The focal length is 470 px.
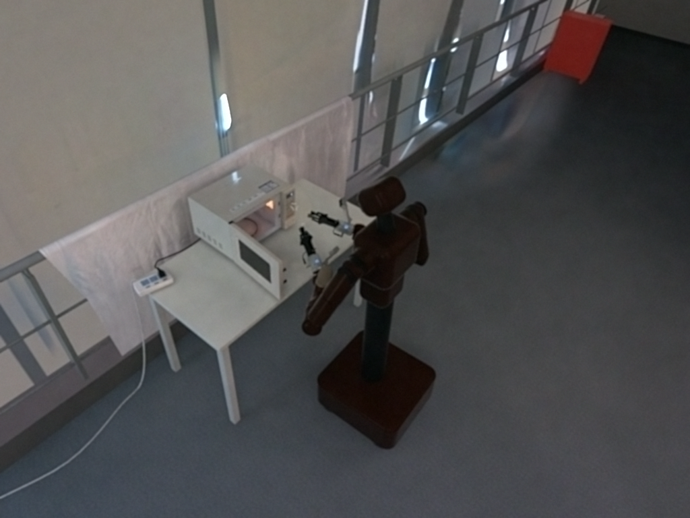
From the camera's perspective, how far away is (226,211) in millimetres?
2310

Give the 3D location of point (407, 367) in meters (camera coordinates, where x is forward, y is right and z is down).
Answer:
(2.611, 0.343, 0.599)

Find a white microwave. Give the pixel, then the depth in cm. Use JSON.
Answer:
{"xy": [248, 194], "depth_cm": 242.2}

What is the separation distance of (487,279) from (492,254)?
0.300 meters

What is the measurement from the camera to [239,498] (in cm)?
231.2

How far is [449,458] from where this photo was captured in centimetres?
252.9

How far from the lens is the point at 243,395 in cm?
271.4

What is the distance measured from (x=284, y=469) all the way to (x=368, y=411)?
1.732 ft

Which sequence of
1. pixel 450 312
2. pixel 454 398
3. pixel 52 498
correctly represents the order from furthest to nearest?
1. pixel 450 312
2. pixel 454 398
3. pixel 52 498

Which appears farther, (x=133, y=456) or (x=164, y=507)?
(x=133, y=456)

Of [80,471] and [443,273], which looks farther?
[443,273]

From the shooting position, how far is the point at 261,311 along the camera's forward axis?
2.207 meters

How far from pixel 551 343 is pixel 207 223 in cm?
231.8

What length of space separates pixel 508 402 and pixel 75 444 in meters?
2.383

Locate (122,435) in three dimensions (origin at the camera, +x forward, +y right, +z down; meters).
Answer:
(2.498, -1.173, 0.928)

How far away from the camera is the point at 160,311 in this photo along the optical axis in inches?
95.71

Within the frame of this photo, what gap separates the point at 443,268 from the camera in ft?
11.810

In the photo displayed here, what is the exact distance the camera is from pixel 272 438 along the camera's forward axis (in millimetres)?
2542

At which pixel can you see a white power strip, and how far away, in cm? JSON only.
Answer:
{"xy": [149, 284], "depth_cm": 224.0}
